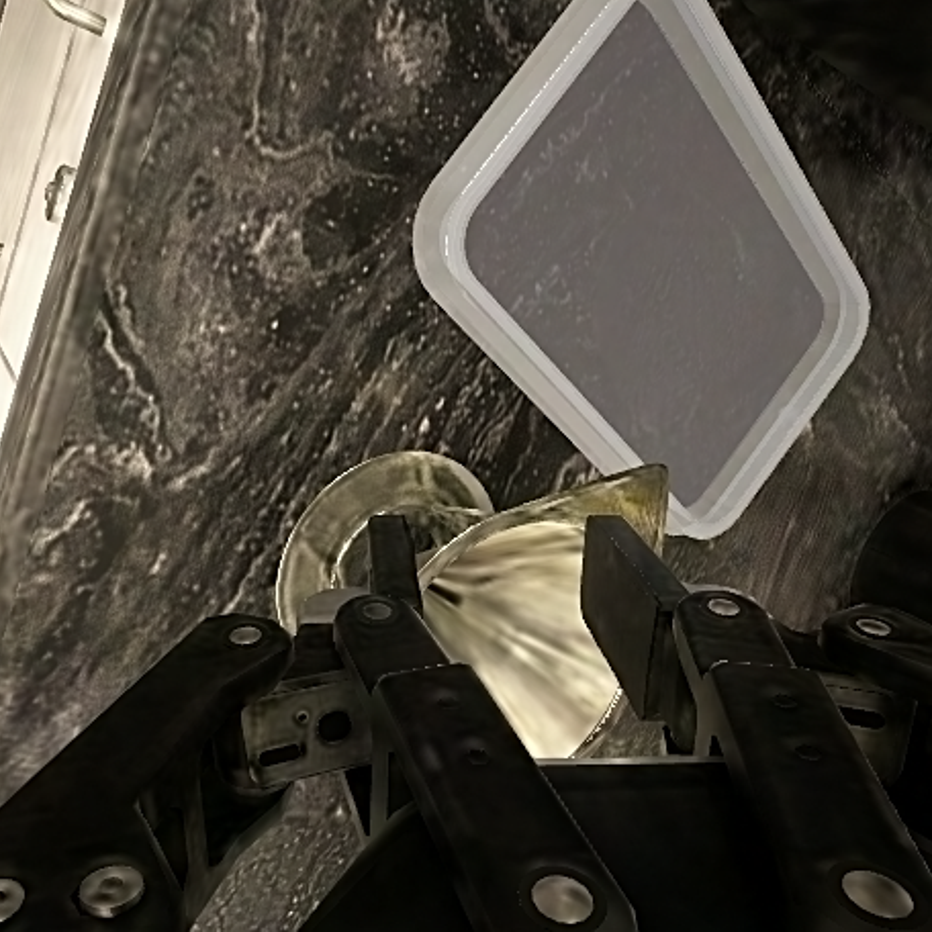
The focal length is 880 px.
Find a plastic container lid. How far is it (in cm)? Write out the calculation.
Position in the image: (689, 221)
Opposite edges: (520, 388), (782, 135)
Size in the image = sqrt((782 - 520)**2 + (388 - 135)**2) = 364 px
Actual size ~ 14.5 cm
Distance = focal length * actual size / size in the image = 880 * 14.5 / 364 = 35.1 cm
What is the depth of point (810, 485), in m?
0.452
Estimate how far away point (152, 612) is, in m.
0.307
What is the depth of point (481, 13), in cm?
29.8
